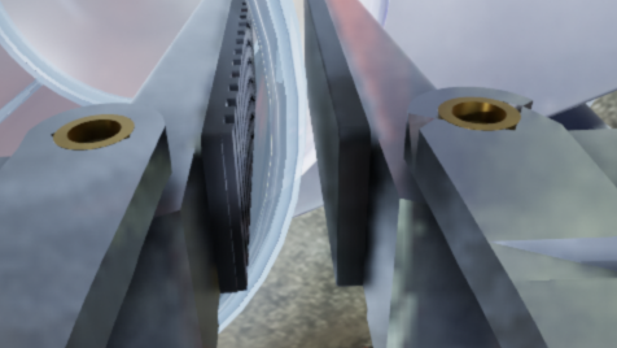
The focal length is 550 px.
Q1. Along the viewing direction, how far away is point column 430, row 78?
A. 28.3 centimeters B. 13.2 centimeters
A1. A. 28.3 centimeters

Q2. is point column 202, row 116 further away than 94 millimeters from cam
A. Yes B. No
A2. B. No

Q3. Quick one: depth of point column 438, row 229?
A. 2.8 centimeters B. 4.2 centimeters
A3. B. 4.2 centimeters

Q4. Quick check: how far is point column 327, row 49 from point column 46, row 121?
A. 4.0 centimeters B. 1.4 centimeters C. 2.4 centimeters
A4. A. 4.0 centimeters

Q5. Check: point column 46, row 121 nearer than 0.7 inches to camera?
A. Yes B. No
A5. B. No

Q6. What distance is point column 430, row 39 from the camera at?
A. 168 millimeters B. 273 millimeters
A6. B. 273 millimeters

